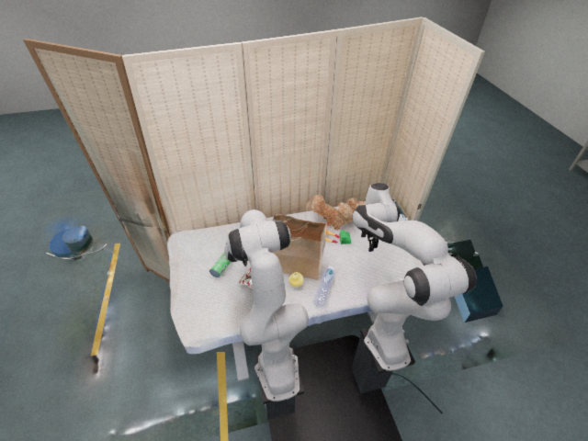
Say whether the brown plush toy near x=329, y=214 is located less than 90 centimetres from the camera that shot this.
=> no
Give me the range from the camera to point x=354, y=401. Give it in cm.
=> roughly 203 centimetres
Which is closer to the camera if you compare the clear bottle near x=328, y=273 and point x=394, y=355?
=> point x=394, y=355
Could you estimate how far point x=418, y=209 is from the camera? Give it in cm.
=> roughly 229 centimetres
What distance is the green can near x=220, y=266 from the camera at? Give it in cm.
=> roughly 189 centimetres
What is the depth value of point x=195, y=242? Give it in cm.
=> roughly 209 centimetres
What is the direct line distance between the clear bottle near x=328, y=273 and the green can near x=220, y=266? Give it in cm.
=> roughly 56 centimetres
